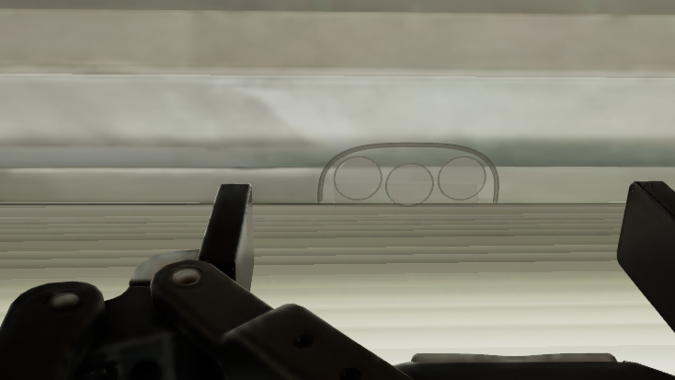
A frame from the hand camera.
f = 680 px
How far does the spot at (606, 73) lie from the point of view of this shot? 20.4 cm
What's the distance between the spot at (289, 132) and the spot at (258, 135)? 1.0 cm
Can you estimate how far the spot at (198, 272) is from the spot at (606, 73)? 14.5 cm
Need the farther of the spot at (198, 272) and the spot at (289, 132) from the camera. the spot at (289, 132)
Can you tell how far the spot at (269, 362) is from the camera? 8.8 cm
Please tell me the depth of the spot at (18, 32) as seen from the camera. 19.9 cm
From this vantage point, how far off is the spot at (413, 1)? 27.1 cm
